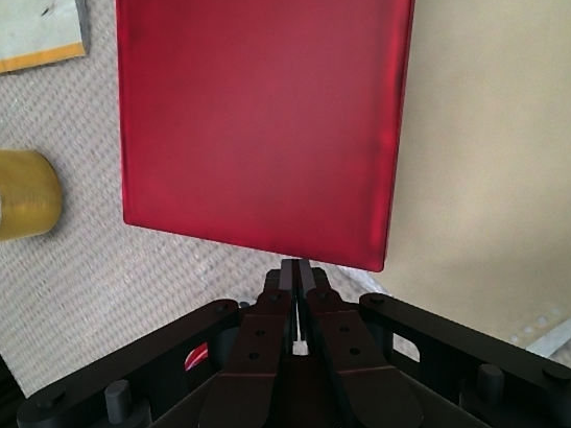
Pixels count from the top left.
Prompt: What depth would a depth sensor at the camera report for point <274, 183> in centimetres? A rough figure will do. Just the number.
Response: 15

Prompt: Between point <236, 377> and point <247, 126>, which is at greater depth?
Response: point <247, 126>

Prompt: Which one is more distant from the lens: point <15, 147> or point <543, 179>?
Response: point <15, 147>

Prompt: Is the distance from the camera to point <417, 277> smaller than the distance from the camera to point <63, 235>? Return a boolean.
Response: true

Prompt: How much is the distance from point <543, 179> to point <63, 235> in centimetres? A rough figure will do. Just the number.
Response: 41

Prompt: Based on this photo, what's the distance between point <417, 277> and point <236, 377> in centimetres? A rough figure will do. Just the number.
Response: 18

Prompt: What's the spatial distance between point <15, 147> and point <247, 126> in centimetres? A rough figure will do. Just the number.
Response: 33

